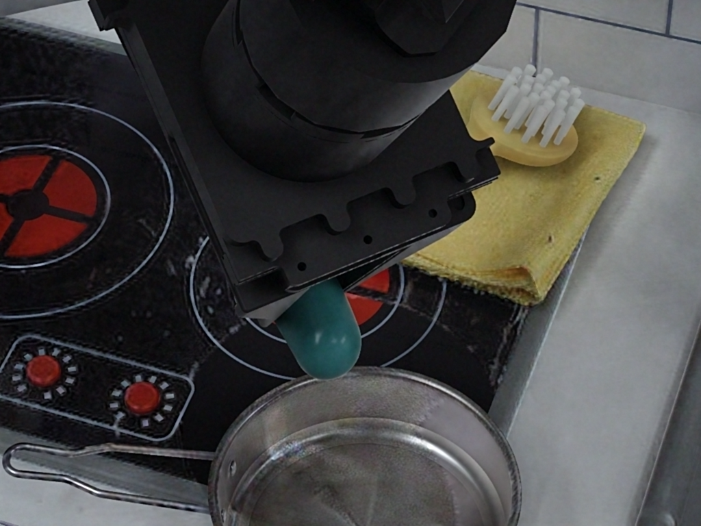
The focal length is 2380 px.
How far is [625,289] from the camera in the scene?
0.846 meters

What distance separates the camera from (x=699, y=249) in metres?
0.858

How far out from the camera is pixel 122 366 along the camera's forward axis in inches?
32.28

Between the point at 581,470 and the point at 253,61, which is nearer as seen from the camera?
the point at 253,61

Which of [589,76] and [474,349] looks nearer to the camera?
[474,349]

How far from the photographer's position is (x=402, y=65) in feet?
1.766

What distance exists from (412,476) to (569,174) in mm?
146

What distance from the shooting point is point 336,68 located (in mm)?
540

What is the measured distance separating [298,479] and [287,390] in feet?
0.102

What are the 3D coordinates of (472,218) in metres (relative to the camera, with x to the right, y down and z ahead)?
(0.044, -0.016, 0.859)

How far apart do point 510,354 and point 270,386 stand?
3.30 inches

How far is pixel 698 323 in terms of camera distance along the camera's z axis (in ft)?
2.739

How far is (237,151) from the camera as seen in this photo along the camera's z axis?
630mm

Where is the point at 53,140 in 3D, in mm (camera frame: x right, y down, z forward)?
(-111, -46, 893)

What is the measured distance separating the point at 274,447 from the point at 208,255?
0.095 m

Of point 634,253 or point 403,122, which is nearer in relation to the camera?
point 403,122

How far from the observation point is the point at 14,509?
785 millimetres
